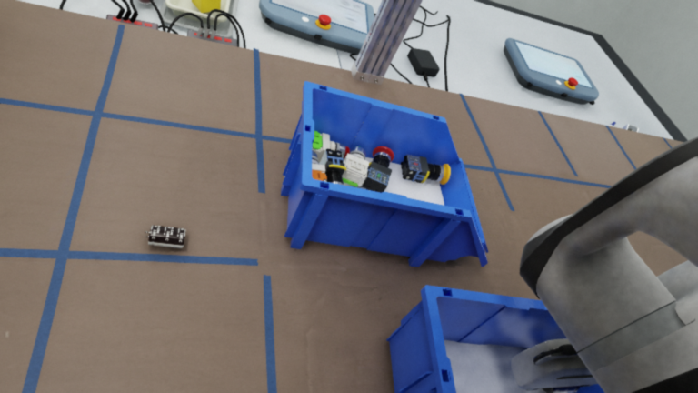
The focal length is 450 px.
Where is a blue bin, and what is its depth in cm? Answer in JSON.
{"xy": [459, 217], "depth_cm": 60.8}
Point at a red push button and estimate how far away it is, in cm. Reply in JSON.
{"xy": [375, 168], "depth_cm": 71.9}
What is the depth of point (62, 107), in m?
0.659
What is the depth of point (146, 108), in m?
0.714
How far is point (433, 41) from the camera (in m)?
1.352
